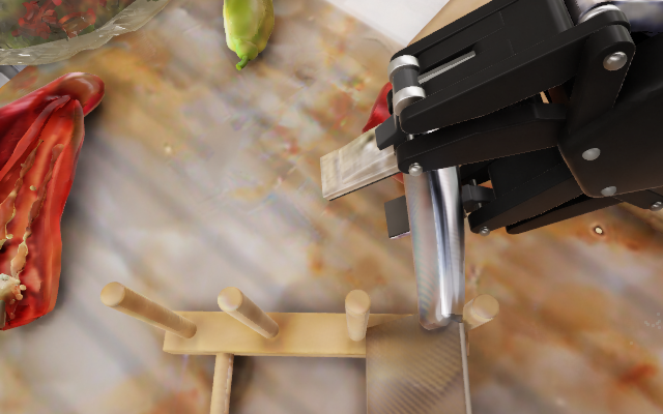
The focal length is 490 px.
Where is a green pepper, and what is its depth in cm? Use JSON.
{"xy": [254, 32], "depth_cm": 33.0}
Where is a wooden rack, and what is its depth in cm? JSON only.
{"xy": [229, 330], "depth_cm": 25.9}
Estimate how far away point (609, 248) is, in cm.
28.2
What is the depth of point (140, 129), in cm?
32.9
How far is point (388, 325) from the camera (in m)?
0.231
